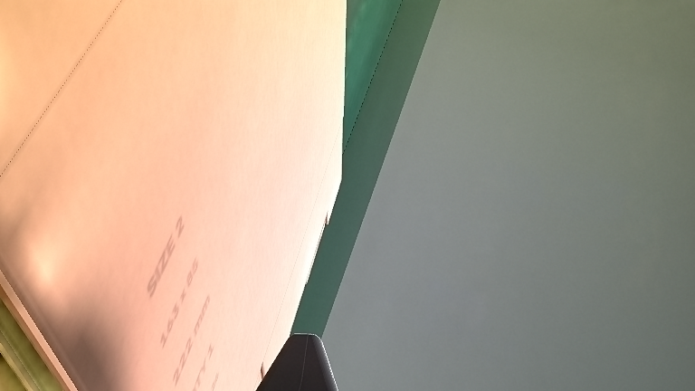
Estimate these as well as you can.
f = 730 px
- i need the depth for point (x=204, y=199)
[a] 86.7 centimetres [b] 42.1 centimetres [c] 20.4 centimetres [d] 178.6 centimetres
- c
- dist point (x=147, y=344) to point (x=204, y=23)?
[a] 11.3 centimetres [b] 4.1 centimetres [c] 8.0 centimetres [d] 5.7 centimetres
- c
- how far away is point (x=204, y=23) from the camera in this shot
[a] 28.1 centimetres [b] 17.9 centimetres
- b
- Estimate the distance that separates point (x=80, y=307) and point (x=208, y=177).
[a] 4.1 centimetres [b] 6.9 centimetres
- b
